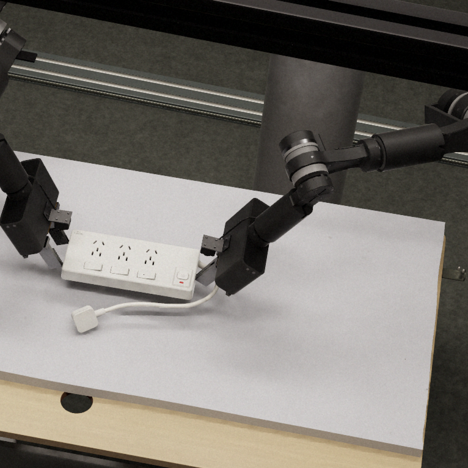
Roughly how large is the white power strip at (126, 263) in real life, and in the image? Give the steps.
Actual span ≈ 21.7 cm
Edge pixels: (65, 253), (195, 275)
Span in the image = sqrt((195 - 65)^2 + (275 - 253)^2) = 132 px
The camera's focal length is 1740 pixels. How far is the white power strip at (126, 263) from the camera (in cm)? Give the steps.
Depth = focal length * actual span / span in the image = 1740 * 21.7 / 132 = 286.0 cm
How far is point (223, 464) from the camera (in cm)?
270.1
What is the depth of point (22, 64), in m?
4.160
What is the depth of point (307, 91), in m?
3.130
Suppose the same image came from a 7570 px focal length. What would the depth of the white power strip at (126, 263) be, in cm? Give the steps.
Depth = focal length * actual span / span in the image = 7570 * 21.7 / 132 = 1244.5 cm
